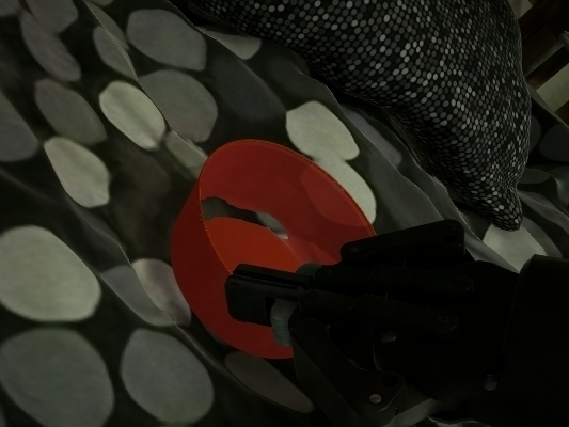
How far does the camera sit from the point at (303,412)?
369 millimetres or so.
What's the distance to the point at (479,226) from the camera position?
Around 647 millimetres.
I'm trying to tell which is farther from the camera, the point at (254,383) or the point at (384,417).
That's the point at (254,383).
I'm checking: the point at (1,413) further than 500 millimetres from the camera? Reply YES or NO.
NO
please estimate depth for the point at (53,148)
I'd estimate 382 millimetres.
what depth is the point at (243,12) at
Looks like 548 millimetres.
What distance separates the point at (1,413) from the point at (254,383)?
Looks like 154 millimetres.
